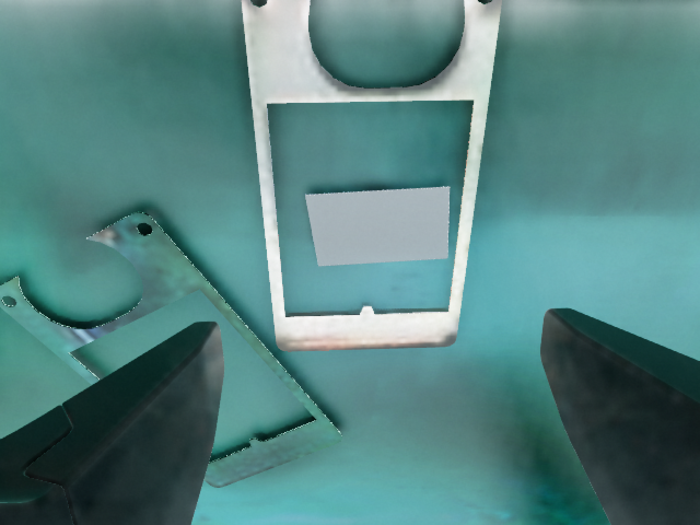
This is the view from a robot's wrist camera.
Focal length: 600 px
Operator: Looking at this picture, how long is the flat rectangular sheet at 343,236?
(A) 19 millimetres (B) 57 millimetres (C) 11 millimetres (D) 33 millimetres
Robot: (D) 33 millimetres
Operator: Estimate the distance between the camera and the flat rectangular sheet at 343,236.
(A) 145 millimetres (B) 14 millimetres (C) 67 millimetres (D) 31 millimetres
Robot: (A) 145 millimetres
